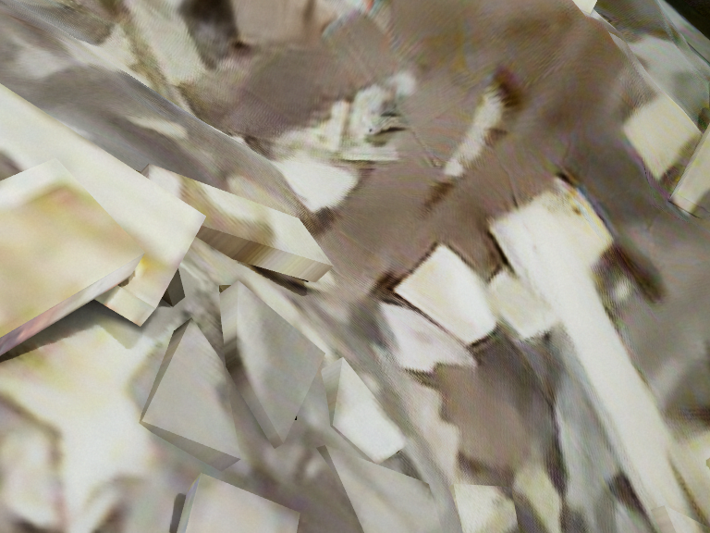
The Euclidean distance from point (604, 508) to the loose scrap slat at (55, 263) measures 70.1 cm.
Compared with the loose scrap slat at (55, 263), point (479, 11) is farther from the lens by 67.3 cm.
Between point (573, 402) and point (569, 206), the one lying at greater depth is point (569, 206).
From where the picture was taken, point (604, 508) is about 91.1 cm away.
The estimated depth of point (75, 415) from the camera is 36.8 cm.
The distance from the camera to point (209, 236) comes out to 61.4 cm.
The range from the camera to point (670, 73) is 141.7 cm.
Straight-line distance, point (670, 73) to point (209, 236): 101.4 cm.
